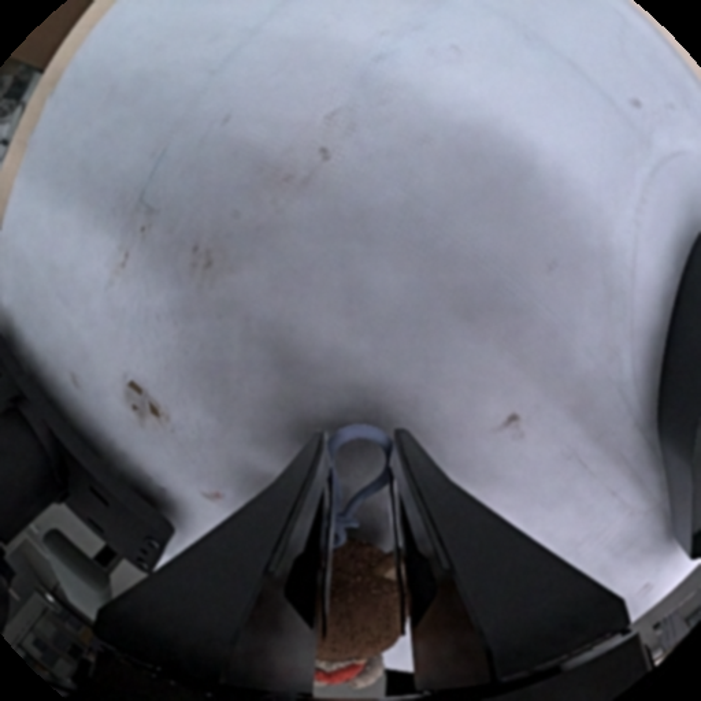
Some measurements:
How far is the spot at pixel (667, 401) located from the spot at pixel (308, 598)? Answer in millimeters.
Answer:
163 millimetres.
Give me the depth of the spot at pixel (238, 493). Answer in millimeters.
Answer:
125 millimetres.
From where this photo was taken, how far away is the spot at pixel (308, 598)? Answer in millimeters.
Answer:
63 millimetres.
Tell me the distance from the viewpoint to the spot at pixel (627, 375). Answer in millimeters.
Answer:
94 millimetres.
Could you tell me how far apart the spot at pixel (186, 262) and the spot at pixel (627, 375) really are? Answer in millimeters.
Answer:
182 millimetres.
